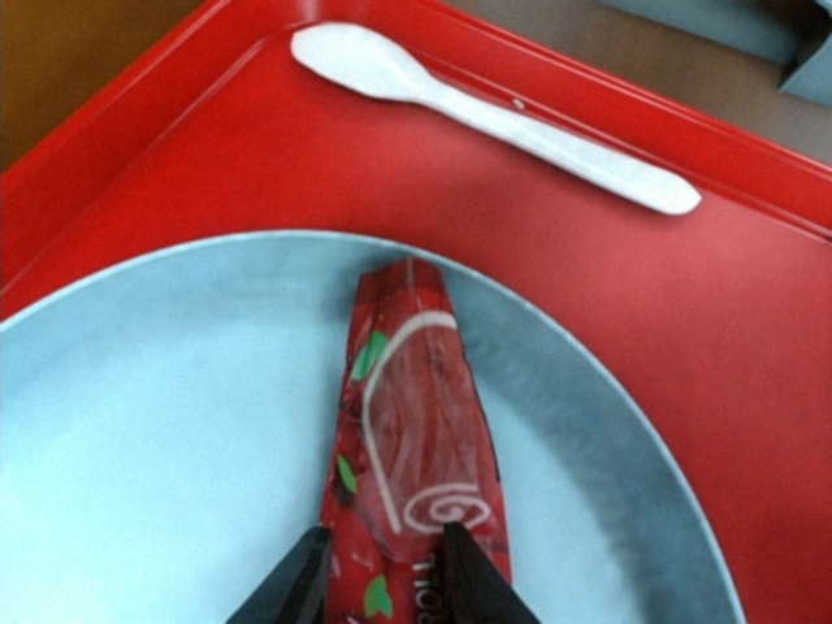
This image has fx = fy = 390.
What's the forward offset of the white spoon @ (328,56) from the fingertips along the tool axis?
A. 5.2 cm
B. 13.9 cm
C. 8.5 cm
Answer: C
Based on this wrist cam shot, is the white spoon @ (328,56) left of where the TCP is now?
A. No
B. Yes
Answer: B
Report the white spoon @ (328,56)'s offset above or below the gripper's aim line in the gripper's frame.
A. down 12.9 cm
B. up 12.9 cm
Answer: B
